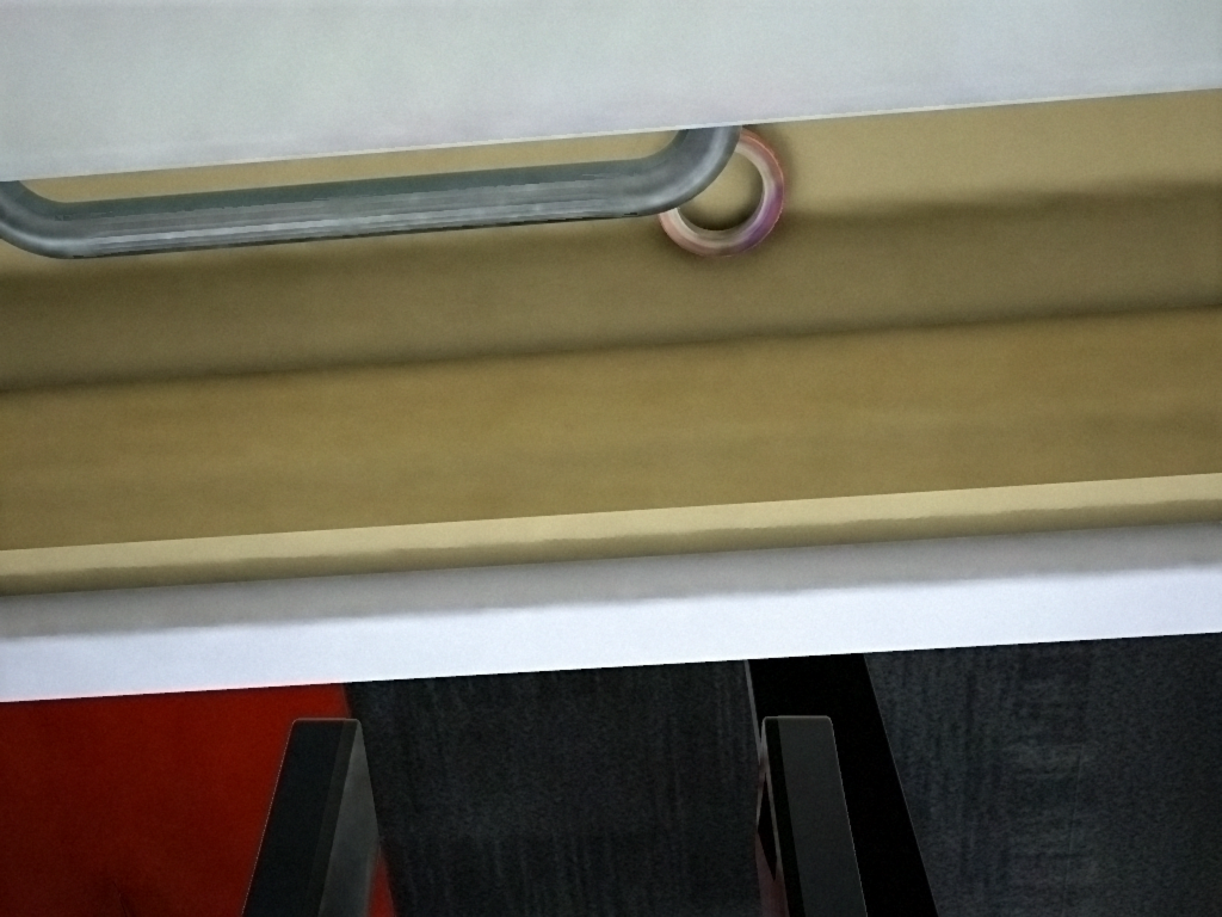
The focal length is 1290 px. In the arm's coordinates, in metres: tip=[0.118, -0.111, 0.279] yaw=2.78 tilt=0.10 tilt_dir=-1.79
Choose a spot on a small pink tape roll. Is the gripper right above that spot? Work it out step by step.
Small pink tape roll: at (758, 148)
Spot straight below the gripper: (606, 158)
Offset right in the picture ≈ 0.042 m
Offset up in the picture ≈ 0.005 m
Picture right, in the arm's axes = (cos(yaw), sin(yaw)) = (cos(2.78), sin(2.78)) = (-0.935, 0.354)
Picture up, in the arm's axes = (-sin(yaw), cos(yaw)) = (-0.354, -0.935)
Move = offset right * picture right + offset up * picture up = 0.042 * (-0.935, 0.354) + 0.005 * (-0.354, -0.935) = (-0.041, 0.010) m
Goal = tip + move = (0.118, -0.111) + (-0.041, 0.010) = (0.077, -0.101) m
Length of the move = sqrt((-0.041)^2 + 0.010^2) = 0.042 m
Lined up (within 0.02 m)? 0.042 >= 0.02, so no
